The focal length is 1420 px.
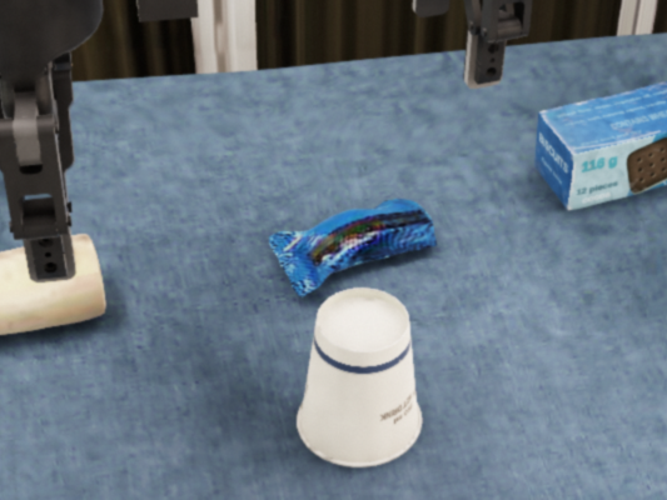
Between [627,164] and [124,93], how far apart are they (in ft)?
1.299

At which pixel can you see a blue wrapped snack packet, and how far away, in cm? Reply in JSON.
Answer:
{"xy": [396, 220], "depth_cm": 97.9}

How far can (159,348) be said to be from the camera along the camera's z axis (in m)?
0.909

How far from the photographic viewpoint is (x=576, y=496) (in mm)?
820

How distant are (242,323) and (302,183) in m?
0.152

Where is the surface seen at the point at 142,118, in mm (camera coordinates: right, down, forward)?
(-148, -102, 1099)

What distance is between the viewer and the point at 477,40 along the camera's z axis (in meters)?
0.810

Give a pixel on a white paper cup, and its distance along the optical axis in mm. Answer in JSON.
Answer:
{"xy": [359, 344], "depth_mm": 802}

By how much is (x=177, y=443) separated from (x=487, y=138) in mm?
373

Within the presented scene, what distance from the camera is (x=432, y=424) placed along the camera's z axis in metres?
0.861

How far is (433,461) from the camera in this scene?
839mm

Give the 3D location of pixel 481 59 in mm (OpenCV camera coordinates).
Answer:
(84, -109, 811)

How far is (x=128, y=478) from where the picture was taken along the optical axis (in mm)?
828

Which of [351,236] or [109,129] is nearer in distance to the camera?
[351,236]

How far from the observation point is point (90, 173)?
3.432 ft

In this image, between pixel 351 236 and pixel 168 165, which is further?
pixel 168 165

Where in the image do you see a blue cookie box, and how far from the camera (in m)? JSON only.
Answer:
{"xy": [601, 156], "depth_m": 0.994}

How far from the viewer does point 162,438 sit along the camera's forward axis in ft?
2.794

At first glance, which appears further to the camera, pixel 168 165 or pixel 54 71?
pixel 168 165

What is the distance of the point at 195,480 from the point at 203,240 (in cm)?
21.5
